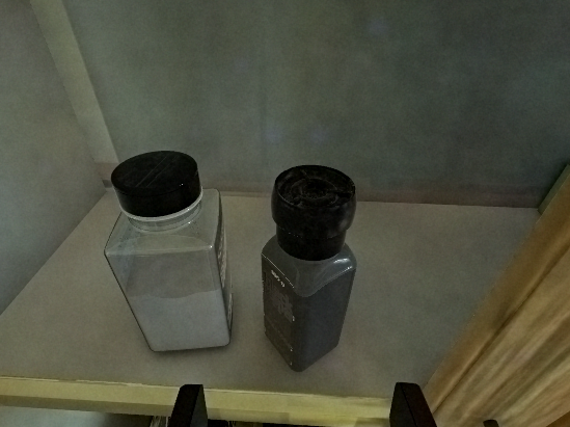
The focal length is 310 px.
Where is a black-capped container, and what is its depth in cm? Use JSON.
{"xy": [152, 251], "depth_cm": 20.4}
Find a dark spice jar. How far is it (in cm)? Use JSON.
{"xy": [307, 322], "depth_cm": 22.0}
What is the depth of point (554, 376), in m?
0.180
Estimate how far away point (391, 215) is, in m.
0.441
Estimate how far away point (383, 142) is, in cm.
40.8
